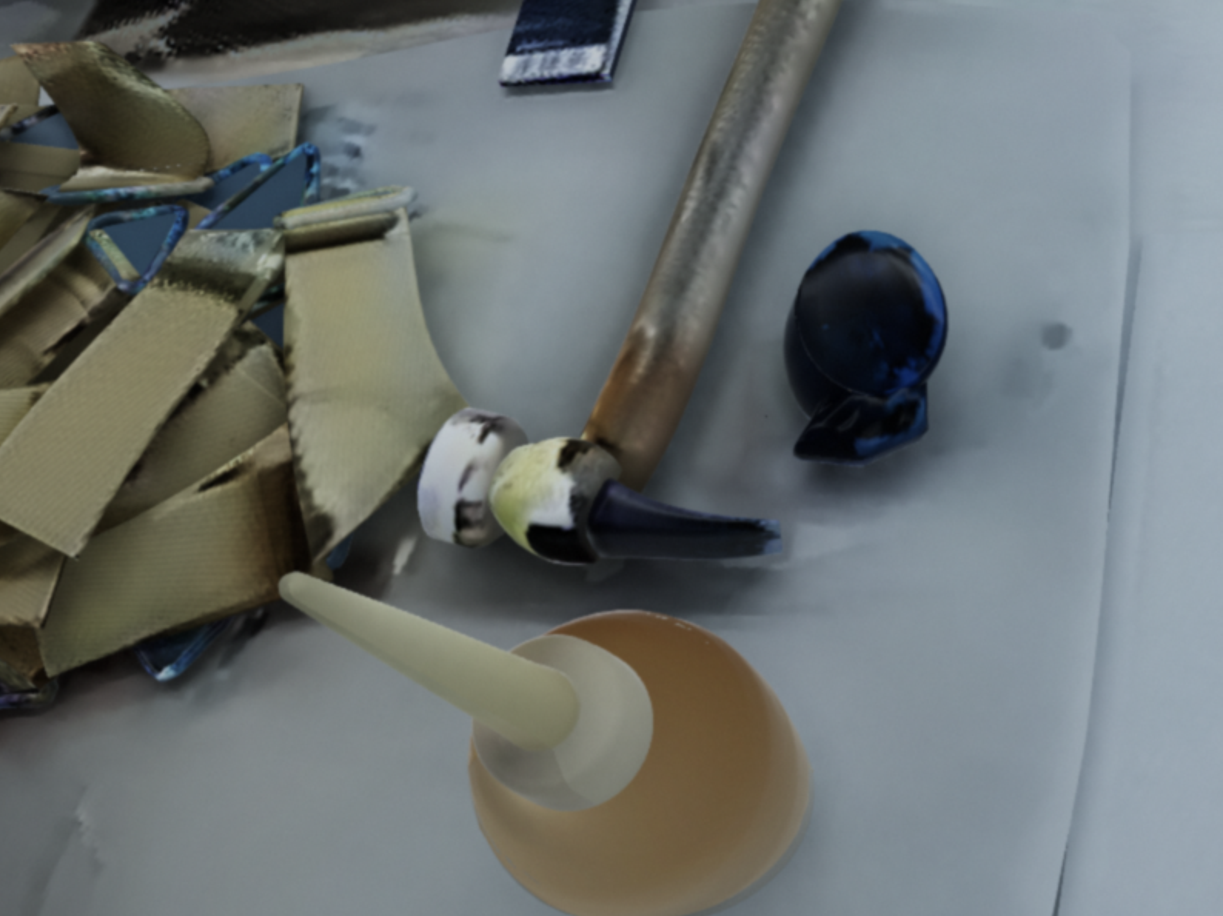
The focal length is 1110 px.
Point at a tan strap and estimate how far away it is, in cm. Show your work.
Position in the image: (74, 481)
Edge pixels: (20, 529), (282, 157)
Size in pixels = √((282 − 20)² + (529 − 157)²) = 455 px
Physical size ≈ 14.5 cm
Distance = focal length × physical size ÷ size in pixels = 1110 × 14.5 ÷ 455 = 35.4 cm
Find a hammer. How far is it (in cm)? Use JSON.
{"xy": [498, 494], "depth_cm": 30.0}
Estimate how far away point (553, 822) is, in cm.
20.2
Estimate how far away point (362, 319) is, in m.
0.339
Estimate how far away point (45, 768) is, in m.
0.335
